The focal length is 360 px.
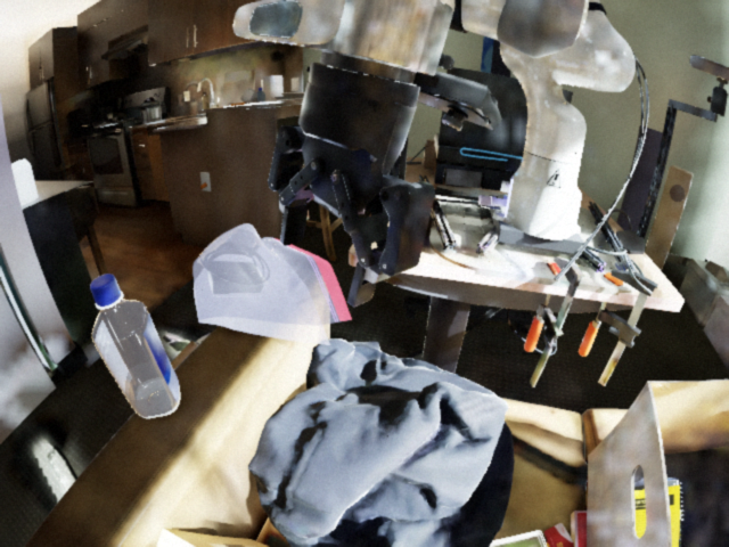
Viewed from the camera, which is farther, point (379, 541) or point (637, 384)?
point (637, 384)

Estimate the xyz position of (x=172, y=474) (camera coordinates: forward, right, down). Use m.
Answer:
(0.299, -0.205, 0.215)

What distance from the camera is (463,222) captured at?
741 mm

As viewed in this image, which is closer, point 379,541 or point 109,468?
point 109,468

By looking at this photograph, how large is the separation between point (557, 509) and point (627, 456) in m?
0.196

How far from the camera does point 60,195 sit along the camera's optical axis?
1.151 metres

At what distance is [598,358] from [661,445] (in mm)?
1341

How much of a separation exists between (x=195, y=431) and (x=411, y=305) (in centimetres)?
126.9

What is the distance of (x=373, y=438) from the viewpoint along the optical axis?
0.432 m

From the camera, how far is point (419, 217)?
214mm

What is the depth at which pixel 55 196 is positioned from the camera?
1123mm

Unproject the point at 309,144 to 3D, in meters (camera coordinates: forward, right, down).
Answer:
(0.250, -0.041, -0.096)

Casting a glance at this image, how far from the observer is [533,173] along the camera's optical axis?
1.844ft

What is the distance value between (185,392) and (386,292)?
1.488 metres

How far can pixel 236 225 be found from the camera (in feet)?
6.681

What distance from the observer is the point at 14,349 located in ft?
2.934

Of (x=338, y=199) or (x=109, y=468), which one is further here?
(x=109, y=468)
